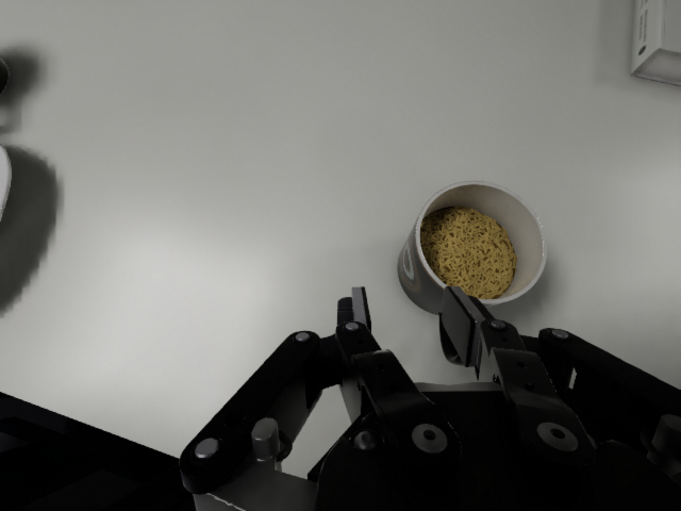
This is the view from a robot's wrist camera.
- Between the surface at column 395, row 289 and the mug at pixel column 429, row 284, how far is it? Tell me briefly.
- Roughly 77 millimetres in a straight line.
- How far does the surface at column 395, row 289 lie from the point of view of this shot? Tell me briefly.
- 303 millimetres, roughly.
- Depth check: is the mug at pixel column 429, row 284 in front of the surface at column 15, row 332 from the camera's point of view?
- Yes
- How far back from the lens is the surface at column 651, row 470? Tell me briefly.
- It's 66 millimetres away.
